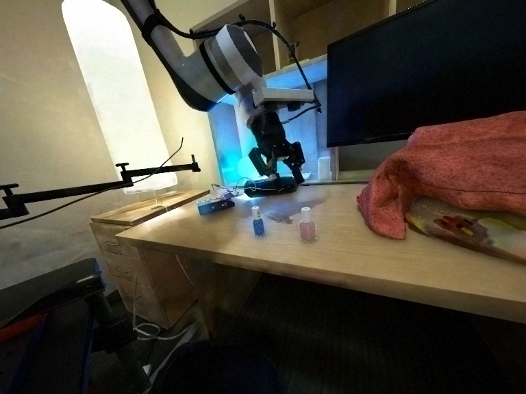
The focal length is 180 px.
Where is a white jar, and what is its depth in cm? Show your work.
Location: (324, 171)
Edges: (323, 157), (323, 180)
Size in the image = 180 − 157 = 23 px
Actual size ≈ 10.2 cm
Depth = focal length × actual size / size in the image = 180 × 10.2 / 23 = 79.8 cm
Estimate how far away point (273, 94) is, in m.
0.326
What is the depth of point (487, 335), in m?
0.743
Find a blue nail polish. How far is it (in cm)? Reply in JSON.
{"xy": [259, 224], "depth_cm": 39.7}
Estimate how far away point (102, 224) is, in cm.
91.9
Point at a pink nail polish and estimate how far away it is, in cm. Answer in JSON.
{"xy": [304, 228], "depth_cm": 35.0}
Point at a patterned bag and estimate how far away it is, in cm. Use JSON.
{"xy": [485, 228], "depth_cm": 24.8}
